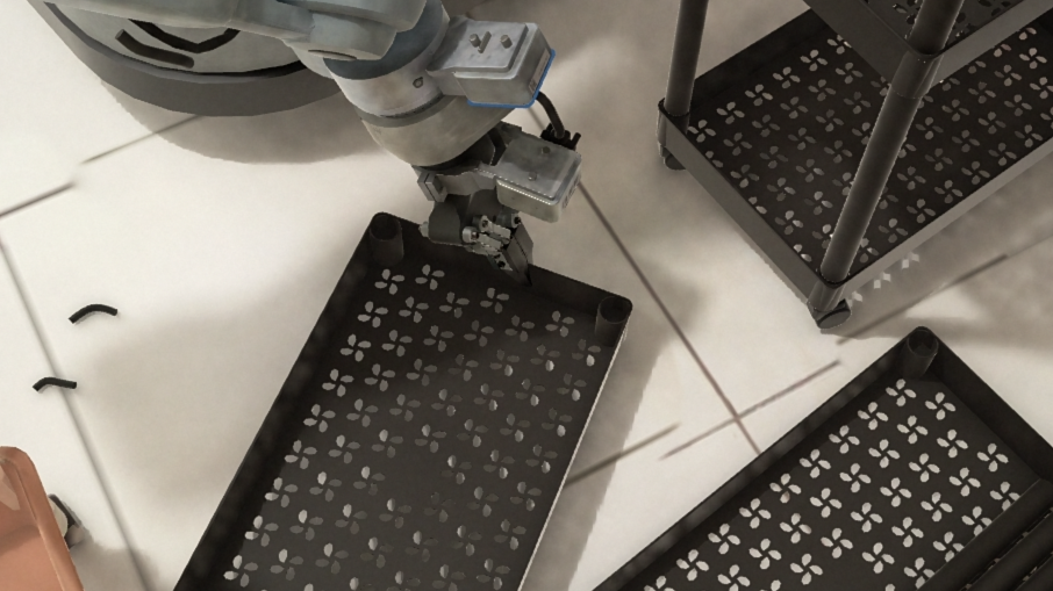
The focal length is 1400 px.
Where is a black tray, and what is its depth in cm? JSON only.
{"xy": [599, 308], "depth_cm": 95.3}
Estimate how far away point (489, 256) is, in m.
0.948
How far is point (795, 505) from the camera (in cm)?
94.7
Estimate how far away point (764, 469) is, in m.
0.955
